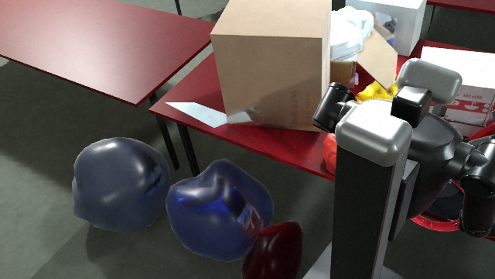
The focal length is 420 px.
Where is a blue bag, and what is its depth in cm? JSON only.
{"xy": [220, 194], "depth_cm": 217.2}
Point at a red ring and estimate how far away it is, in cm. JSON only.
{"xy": [431, 225], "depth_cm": 157.2}
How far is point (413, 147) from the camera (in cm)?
107.8
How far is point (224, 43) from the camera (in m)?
1.807
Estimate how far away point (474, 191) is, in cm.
105.2
